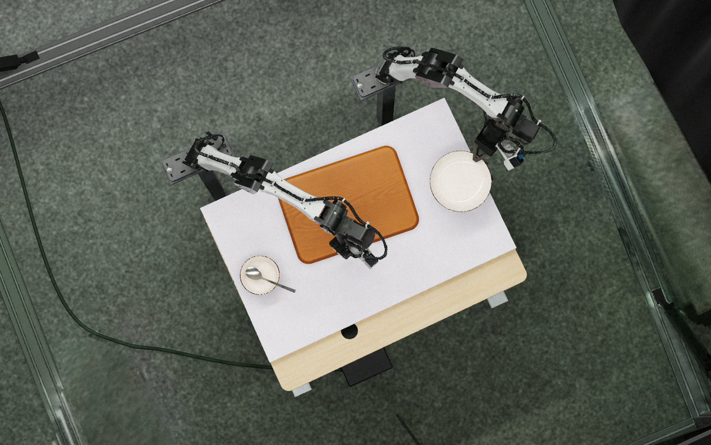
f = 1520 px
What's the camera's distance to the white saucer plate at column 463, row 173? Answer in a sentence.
That's 4.44 m.
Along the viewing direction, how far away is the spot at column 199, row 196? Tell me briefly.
5.18 m or so.
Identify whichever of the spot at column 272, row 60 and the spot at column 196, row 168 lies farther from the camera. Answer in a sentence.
It would be the spot at column 272, row 60.
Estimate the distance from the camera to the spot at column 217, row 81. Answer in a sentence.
It's about 5.23 m away.
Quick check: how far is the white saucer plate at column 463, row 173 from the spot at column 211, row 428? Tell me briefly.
Estimated: 1.31 m.
